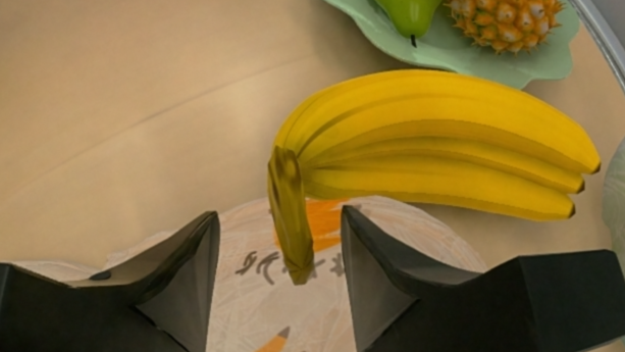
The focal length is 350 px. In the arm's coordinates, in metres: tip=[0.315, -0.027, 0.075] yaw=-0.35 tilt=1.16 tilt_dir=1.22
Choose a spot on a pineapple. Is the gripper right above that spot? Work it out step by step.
Pineapple: pixel (517, 0)
Where the gripper would land: (282, 217)
Error right in the picture ~ 0.155 m
Error up in the picture ~ 0.132 m
Picture right, in the arm's axes = (cos(yaw), sin(yaw)) = (cos(-0.35), sin(-0.35)) = (0.939, -0.343)
Picture up, in the arm's axes = (-sin(yaw), cos(yaw)) = (0.343, 0.939)
Move = error right * picture right + error up * picture up = 0.155 * (0.939, -0.343) + 0.132 * (0.343, 0.939) = (0.191, 0.071) m
Goal = tip + move = (0.315, -0.027) + (0.191, 0.071) = (0.506, 0.044) m
Distance to move = sqrt(0.191**2 + 0.071**2) = 0.204 m
Lined up (within 0.02 m)? 0.204 >= 0.02, so no
